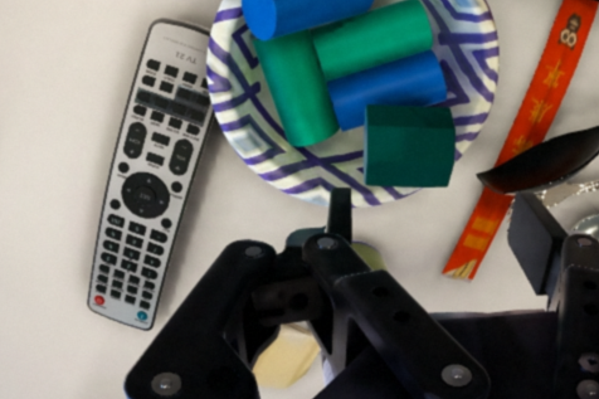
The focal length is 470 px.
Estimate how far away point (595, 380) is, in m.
0.065
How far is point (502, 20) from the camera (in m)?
0.269
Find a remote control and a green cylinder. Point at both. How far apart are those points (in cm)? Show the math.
Remote control: pixel (171, 147), depth ≈ 24.4 cm
Green cylinder: pixel (347, 38), depth ≈ 22.9 cm
Difference in the image plane ≈ 11.1 cm
Depth difference = 24.4 - 22.9 = 1.5 cm
Total distance = sqrt(difference in the image plane^2 + depth difference^2) = sqrt(11.1^2 + 1.5^2) = 11.2 cm
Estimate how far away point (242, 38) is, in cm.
22.5
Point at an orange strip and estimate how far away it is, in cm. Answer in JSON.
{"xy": [574, 30], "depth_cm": 27.2}
